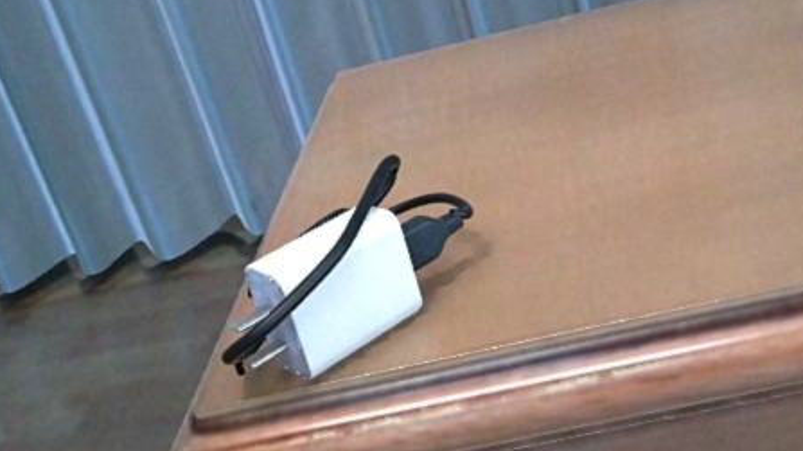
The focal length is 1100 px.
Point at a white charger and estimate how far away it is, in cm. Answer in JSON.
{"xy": [329, 336], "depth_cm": 33.7}
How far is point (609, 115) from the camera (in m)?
0.49
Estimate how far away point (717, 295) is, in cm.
32.4
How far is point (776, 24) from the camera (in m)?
0.56
